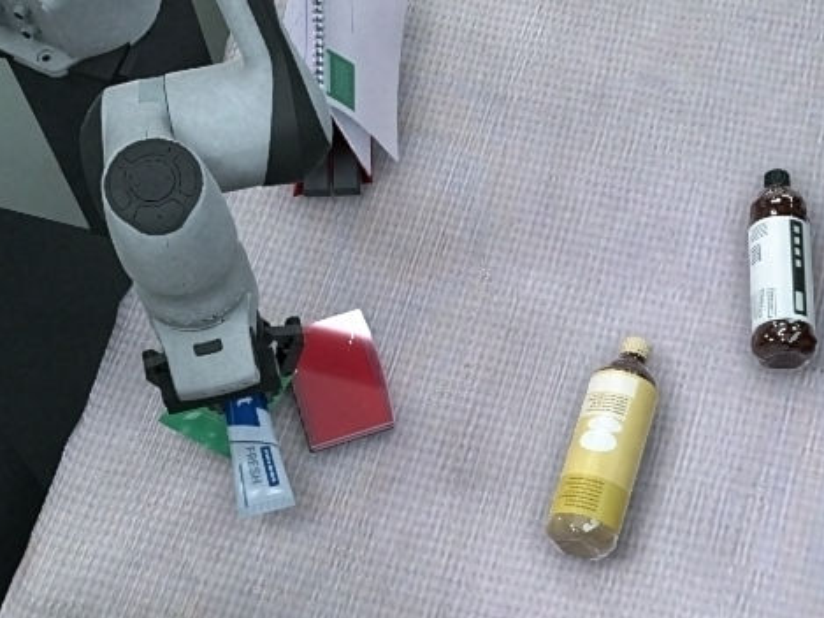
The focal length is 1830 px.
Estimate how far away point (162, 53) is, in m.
1.89
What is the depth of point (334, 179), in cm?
174.7
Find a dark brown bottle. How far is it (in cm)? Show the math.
Location: (789, 288)
Endpoints: (779, 182), (785, 370)
Span in the image = √((785 − 779)² + (370 − 182)²) = 188 px
Actual span ≈ 17.9 cm
Depth = focal length × actual span / span in the image = 1830 × 17.9 / 188 = 174.2 cm
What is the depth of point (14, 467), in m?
1.80
